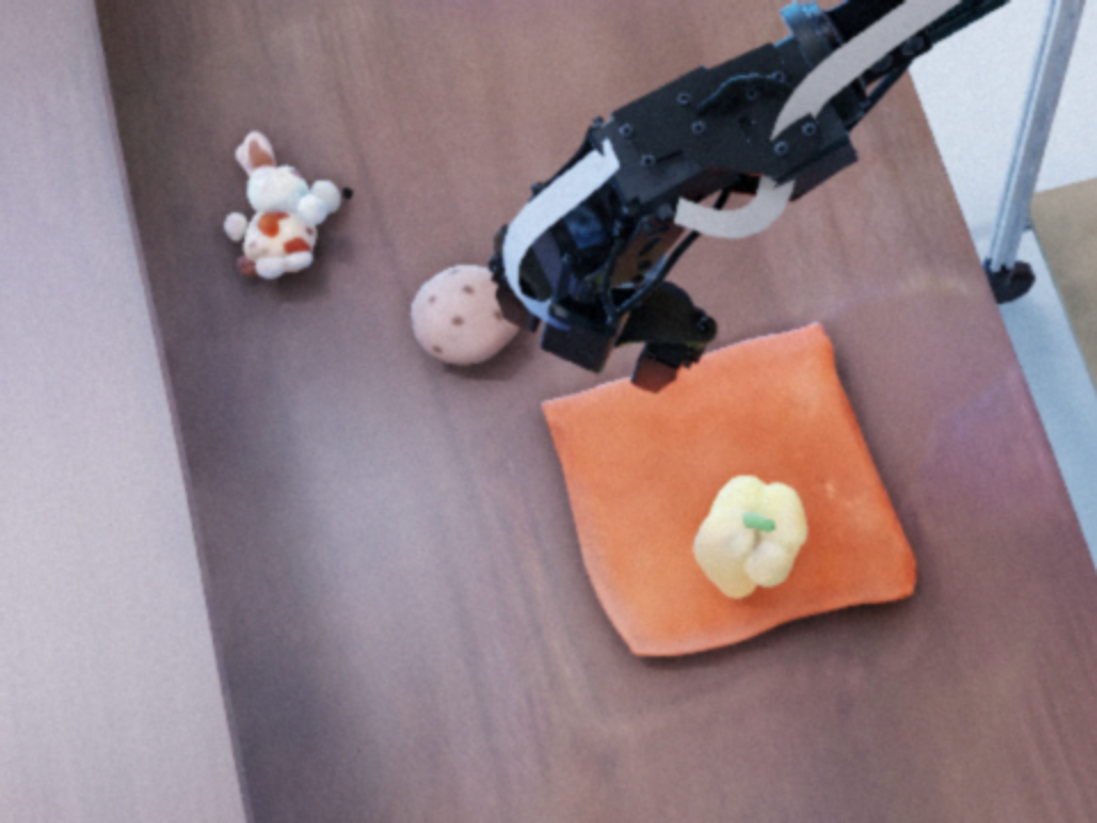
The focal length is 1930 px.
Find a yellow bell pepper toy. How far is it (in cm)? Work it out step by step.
Pixel: (743, 520)
Endpoints: (708, 516), (792, 558)
Apparent size = √((792 − 708)² + (558 − 516)²) = 94 px
Real size ≈ 4.3 cm
Depth = focal length × real size ÷ apparent size = 1930 × 4.3 ÷ 94 = 88.3 cm
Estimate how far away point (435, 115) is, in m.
1.043
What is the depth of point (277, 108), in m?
1.045
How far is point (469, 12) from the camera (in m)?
1.069
